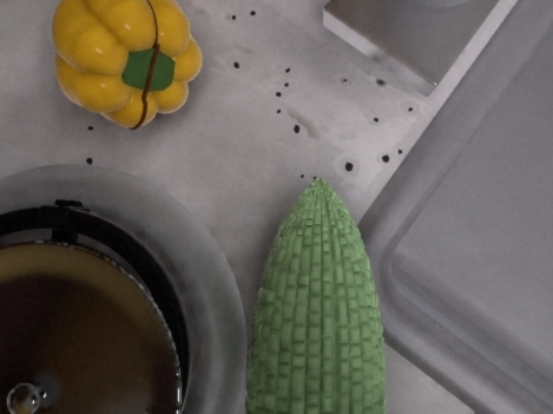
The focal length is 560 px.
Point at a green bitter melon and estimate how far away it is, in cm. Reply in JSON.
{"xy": [311, 251], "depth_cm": 16.3}
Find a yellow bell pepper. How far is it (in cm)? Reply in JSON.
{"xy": [127, 61], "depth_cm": 17.0}
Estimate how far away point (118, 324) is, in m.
0.174
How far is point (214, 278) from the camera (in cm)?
19.0
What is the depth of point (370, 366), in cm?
15.8
